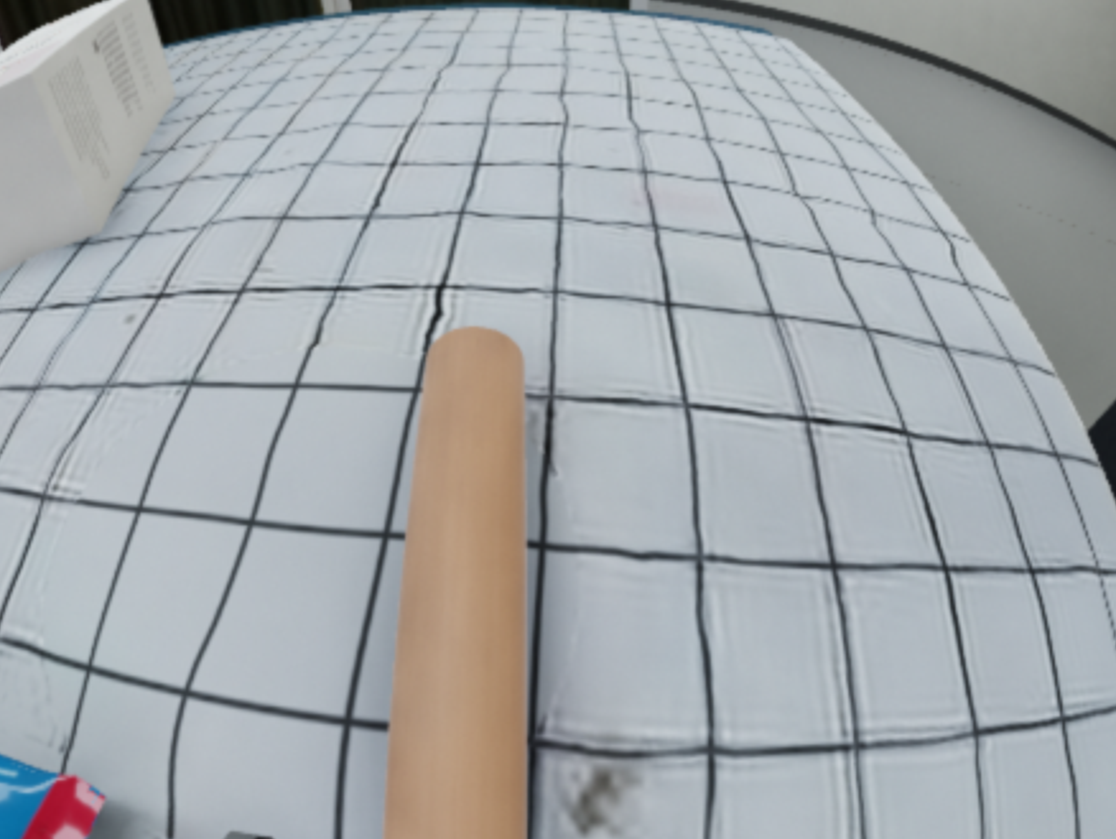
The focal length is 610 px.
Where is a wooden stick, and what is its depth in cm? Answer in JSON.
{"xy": [467, 745], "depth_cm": 9.7}
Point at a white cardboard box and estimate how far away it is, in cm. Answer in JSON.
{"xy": [62, 82], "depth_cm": 18.5}
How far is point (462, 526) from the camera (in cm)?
12.0
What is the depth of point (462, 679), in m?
0.10
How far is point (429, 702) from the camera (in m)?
0.10
